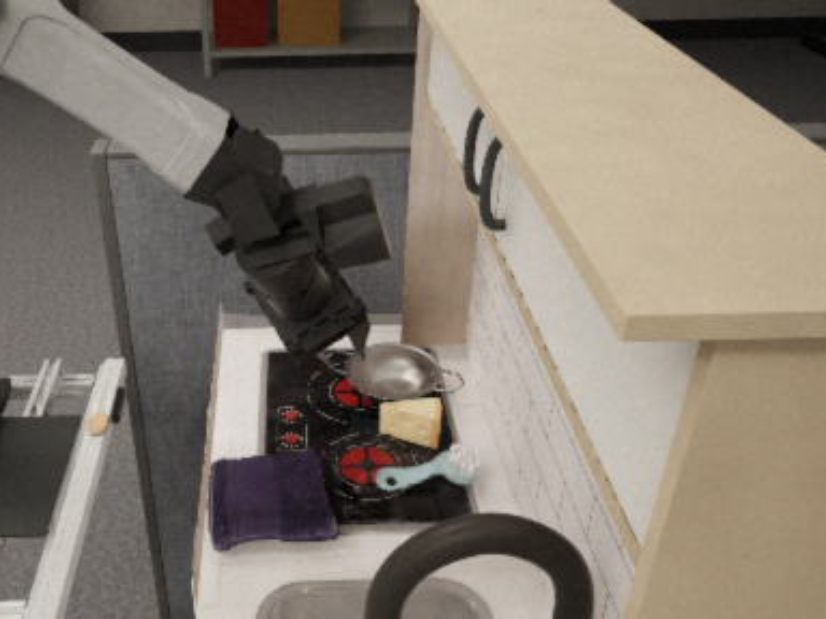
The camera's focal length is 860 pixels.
the light blue brush seen at x=463, y=465 range from camera: 30.2 inches
the yellow cheese seen at x=418, y=420_width: 1.6 inches
d(the light blue brush seen at x=463, y=465, the purple folded towel seen at x=250, y=499): 7.5 inches
the purple folded towel seen at x=250, y=499 - width: 4.1 inches
length of the yellow cheese seen at x=418, y=420: 2.3 inches
farthest of the purple folded towel seen at x=250, y=499 and the metal pan seen at x=381, y=379: The metal pan
